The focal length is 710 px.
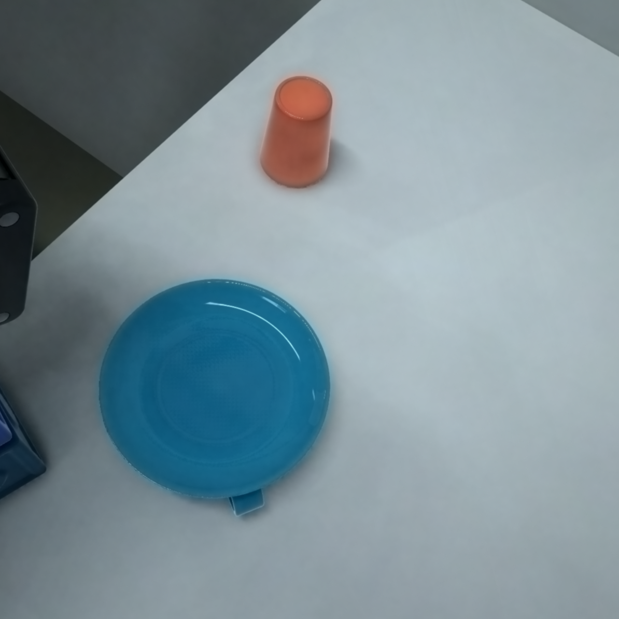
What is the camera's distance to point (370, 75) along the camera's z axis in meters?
0.458

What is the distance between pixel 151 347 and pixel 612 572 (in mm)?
241

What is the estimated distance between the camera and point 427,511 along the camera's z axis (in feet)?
1.113

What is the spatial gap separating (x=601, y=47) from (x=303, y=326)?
33.5 cm

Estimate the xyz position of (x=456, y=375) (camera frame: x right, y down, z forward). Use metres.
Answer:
(0.077, 0.035, 0.372)

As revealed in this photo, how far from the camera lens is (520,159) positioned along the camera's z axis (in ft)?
1.451

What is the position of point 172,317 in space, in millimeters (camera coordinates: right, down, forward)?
(-61, 3, 318)

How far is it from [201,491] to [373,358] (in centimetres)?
12.6

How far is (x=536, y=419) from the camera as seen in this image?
0.367m

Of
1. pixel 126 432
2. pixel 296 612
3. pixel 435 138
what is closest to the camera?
pixel 126 432

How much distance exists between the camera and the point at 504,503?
0.345m

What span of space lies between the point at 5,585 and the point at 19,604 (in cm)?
1.1

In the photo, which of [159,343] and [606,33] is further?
[606,33]

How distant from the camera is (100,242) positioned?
0.381 metres

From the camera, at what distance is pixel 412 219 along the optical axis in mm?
412

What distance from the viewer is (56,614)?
0.301m

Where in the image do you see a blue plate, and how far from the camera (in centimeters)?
(170, 377), 30.7 centimeters

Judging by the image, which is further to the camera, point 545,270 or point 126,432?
point 545,270
